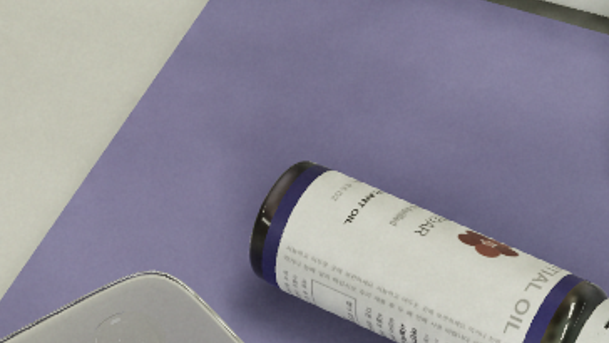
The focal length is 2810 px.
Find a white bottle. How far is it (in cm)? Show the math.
Location: (420, 308)
Opposite edges: (394, 341), (448, 220)
Size in pixels = √((448 − 394)² + (341 − 220)²) = 133 px
Physical size ≈ 2.3 cm
Distance = focal length × physical size / size in pixels = 2810 × 2.3 / 133 = 48.6 cm
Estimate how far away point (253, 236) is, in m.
0.505
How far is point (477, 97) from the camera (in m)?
0.553
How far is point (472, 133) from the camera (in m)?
0.547
